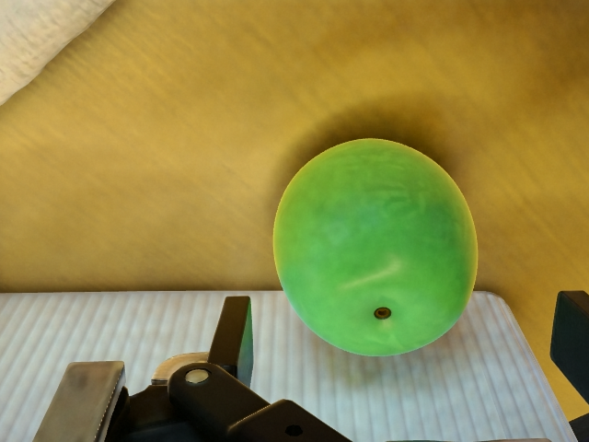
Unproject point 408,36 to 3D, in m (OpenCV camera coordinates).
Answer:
(0.041, -0.067, 0.204)

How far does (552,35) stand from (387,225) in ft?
0.316

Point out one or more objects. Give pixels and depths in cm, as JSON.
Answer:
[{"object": "green apple", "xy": [366, 202], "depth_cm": 18.5}]

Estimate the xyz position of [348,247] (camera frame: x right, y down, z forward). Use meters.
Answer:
(0.017, 0.009, 0.182)

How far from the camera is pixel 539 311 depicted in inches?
11.43

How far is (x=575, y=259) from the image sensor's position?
0.269 meters

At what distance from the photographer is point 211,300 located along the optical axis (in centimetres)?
27.2

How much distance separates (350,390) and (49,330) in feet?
0.454

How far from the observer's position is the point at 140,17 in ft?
0.657

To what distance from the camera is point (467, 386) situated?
229 mm

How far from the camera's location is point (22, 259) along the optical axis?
0.882 ft

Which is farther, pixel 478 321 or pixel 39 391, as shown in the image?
pixel 478 321

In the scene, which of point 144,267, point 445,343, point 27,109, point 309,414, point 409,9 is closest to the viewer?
point 309,414

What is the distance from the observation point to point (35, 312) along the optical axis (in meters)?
0.266

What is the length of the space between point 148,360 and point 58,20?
0.451 feet

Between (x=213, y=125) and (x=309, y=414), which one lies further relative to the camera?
(x=213, y=125)

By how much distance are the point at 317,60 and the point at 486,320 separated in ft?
0.469

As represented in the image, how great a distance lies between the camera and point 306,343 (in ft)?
0.813
